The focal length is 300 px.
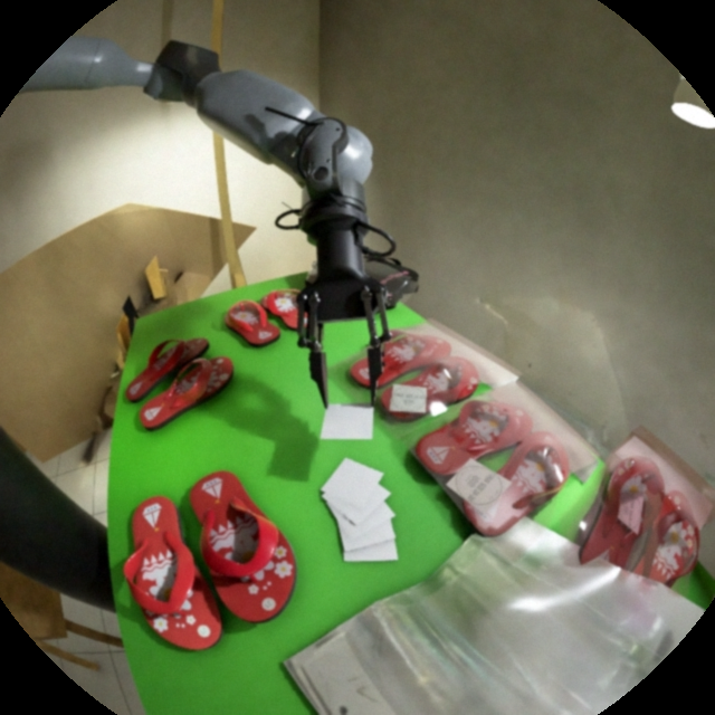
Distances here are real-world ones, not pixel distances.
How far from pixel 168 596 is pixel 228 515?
0.105 m

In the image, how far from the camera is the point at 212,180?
1.229 meters

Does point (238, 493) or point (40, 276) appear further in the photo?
point (40, 276)

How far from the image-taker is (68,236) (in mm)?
602

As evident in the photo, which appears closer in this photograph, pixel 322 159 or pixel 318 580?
pixel 318 580

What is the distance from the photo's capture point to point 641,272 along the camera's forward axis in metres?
0.419

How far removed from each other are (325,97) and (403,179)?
817 mm

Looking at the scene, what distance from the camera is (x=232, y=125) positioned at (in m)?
0.265

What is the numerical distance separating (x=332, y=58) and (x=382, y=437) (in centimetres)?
175.1

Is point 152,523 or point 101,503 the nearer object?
point 152,523

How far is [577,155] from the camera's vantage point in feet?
1.449

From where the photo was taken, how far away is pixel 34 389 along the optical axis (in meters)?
0.743

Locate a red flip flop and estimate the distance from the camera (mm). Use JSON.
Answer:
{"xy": [179, 397], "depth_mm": 351}

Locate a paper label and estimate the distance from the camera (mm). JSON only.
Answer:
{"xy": [352, 418], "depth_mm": 287}

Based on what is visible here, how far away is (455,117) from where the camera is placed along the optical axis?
0.672 m

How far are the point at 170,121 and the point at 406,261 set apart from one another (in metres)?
1.385

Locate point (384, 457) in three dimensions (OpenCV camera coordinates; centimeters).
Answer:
(3.1, 11.2, 31.8)

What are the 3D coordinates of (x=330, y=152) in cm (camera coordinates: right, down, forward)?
(-2.8, -21.0, 25.3)

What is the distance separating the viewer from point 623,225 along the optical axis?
1.374 ft
